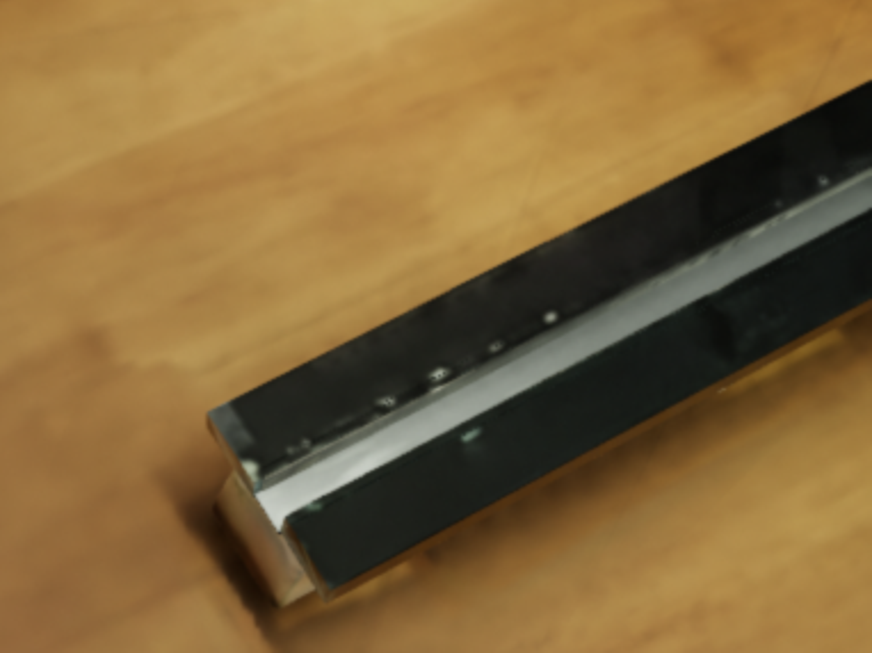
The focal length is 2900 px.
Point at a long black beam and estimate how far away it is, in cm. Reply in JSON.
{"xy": [521, 357], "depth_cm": 92.3}
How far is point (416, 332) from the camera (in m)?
0.91
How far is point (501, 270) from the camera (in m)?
0.93
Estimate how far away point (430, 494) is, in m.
0.88
